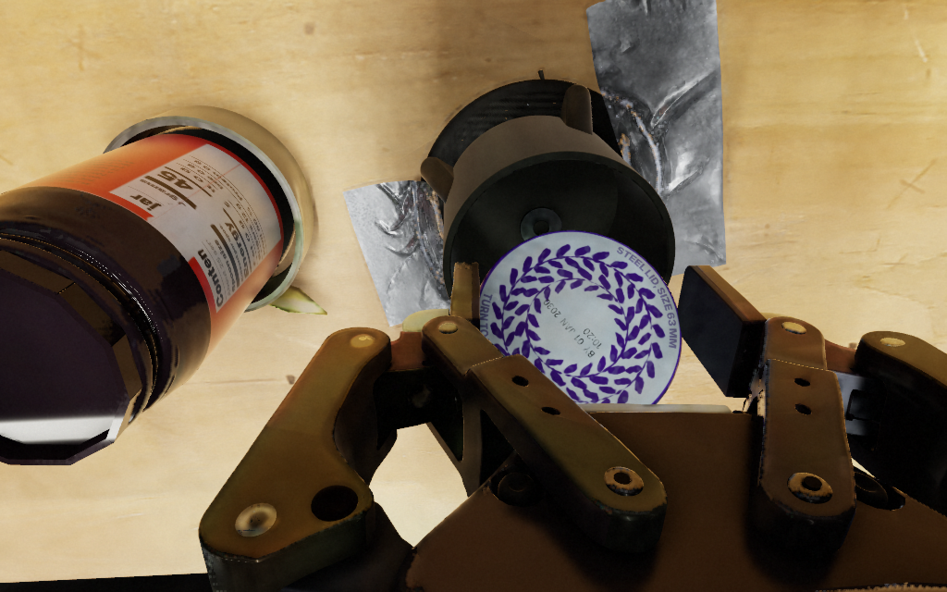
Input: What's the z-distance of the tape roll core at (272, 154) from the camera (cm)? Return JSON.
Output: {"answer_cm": 21.6}
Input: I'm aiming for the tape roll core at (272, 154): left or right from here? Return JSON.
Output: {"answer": "left"}
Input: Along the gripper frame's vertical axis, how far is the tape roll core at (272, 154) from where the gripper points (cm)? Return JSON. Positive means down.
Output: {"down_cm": -2.9}
